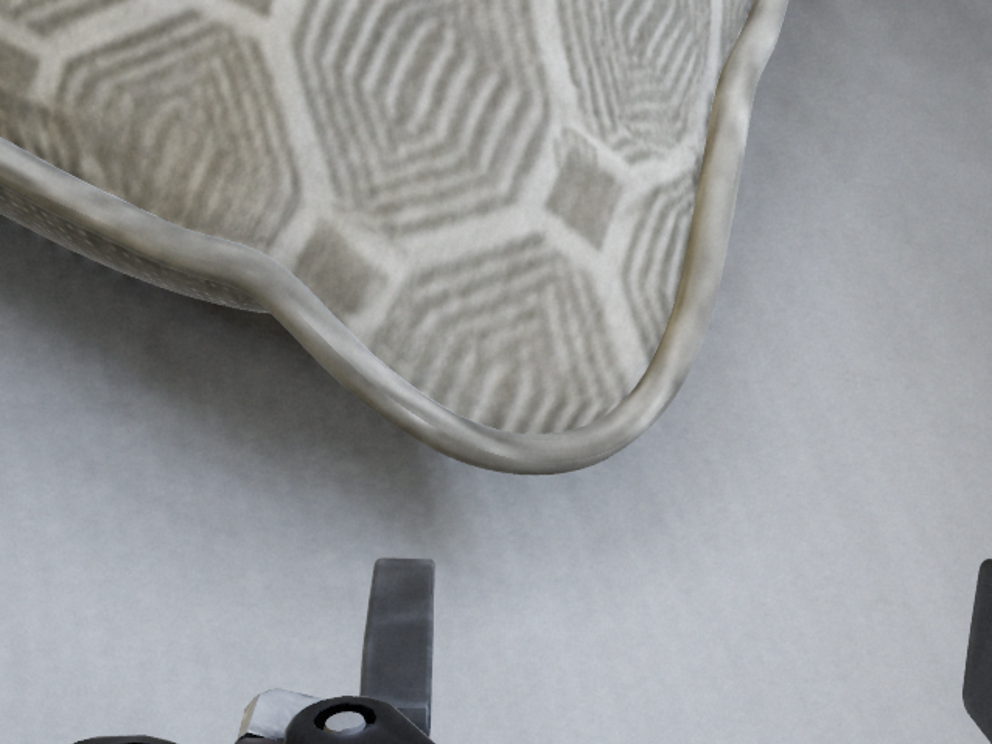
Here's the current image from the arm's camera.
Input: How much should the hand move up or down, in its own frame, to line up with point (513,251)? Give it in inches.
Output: 1.4 inches up
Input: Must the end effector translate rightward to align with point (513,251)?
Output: No
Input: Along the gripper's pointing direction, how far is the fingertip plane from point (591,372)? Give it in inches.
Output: About 2.1 inches
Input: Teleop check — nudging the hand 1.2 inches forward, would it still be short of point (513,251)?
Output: Yes
